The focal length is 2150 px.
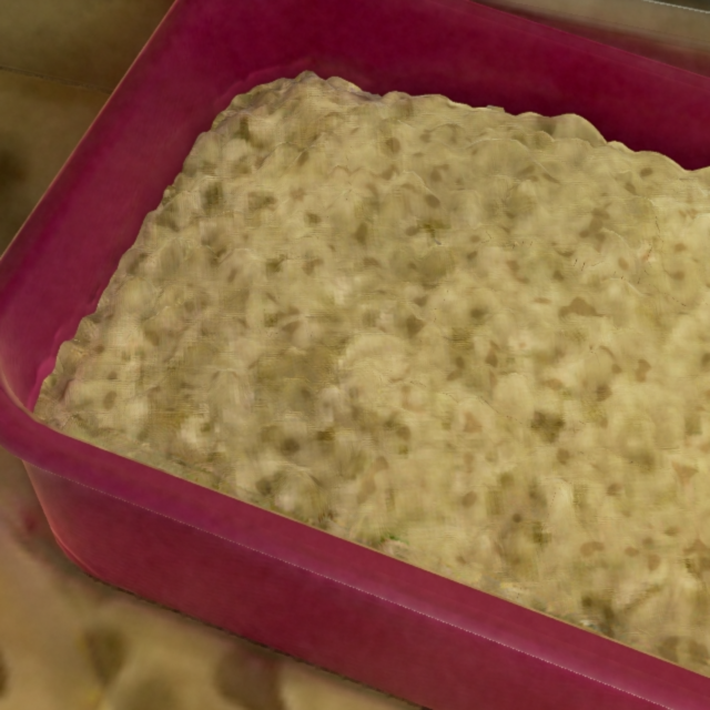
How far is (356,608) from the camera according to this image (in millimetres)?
495

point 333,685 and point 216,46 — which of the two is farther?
point 216,46

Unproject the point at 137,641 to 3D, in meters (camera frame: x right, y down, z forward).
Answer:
(-0.055, 0.072, 0.538)

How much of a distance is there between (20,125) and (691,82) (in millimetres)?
205

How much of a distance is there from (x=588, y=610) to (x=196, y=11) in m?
0.198

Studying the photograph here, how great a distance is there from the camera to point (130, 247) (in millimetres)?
566

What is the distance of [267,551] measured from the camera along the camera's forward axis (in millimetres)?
476

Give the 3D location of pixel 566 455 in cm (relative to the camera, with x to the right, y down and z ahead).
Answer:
(5.0, 2.4, 50.7)

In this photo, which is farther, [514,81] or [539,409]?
[514,81]

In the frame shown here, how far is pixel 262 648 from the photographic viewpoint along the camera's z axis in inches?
21.21

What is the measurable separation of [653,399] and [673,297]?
0.031m

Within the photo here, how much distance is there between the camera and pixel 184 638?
0.539m

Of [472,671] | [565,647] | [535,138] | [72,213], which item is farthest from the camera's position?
[535,138]

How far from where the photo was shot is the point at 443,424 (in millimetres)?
505

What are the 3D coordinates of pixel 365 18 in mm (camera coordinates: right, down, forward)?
(3, -92, 590)

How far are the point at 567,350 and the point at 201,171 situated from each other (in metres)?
0.122

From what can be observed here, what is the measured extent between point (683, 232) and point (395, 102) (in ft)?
0.297

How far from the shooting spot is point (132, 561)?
52.6cm

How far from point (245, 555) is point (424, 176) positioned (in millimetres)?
118

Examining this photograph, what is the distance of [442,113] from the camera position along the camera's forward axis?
1.915 feet

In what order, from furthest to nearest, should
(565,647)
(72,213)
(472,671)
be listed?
(72,213) > (472,671) > (565,647)

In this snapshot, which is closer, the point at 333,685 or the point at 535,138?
the point at 333,685

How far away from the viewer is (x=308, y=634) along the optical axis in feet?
1.700
